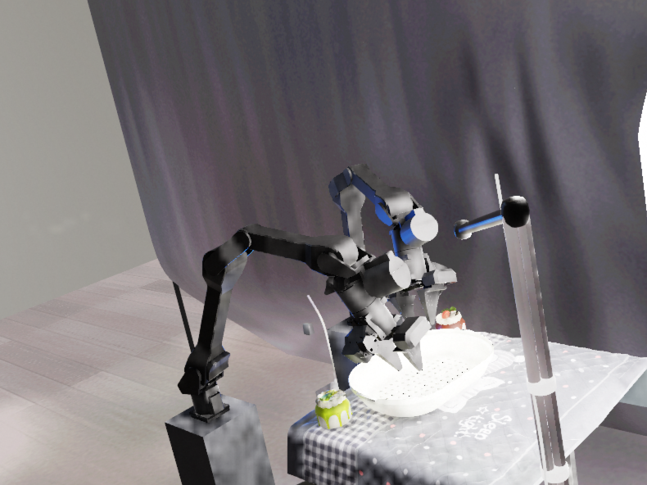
(1) Give the depth of the point at (432, 264) relative to the camera. (Unit: meters)
Solution: 1.52 meters, roughly.
(2) How far is the point at (518, 427) located from the point at (380, 296), in meters?
Solution: That's roughly 0.34 meters.
(3) What distance separates the point at (432, 264) from the point at (610, 406), in meters?
Solution: I get 0.44 meters.
(4) How far is it from the point at (429, 391) over to the point at (571, 388), in meters?
Solution: My estimate is 0.27 meters.
(5) Estimate the distance from the camera to the point at (429, 391). (Unit: meters)
Solution: About 1.44 meters.
(6) Would the point at (518, 427) be more than 0.94 meters from the camera in this shot? Yes or no?
Solution: yes
